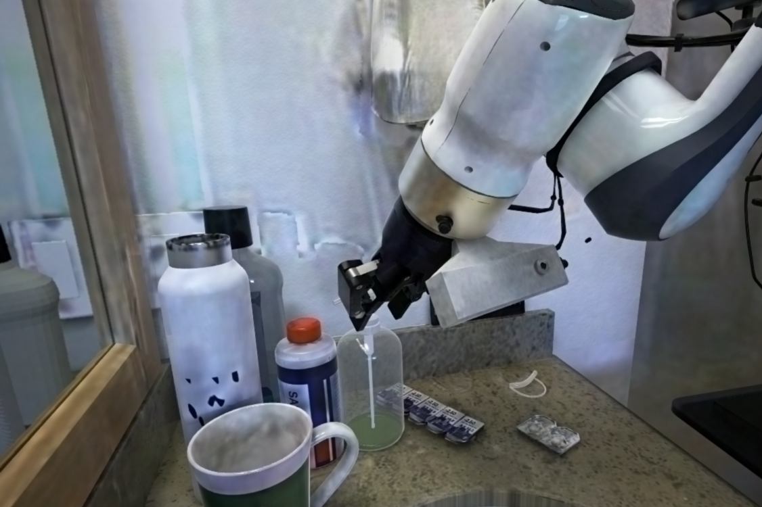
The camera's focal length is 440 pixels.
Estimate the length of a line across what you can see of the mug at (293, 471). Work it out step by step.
Actual size: about 12.5 cm
Opposite edges: (193, 471), (349, 471)
Apparent size = 349 - 193 = 156 px
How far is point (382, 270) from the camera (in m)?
0.386
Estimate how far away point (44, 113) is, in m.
0.347
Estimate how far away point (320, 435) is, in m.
0.367
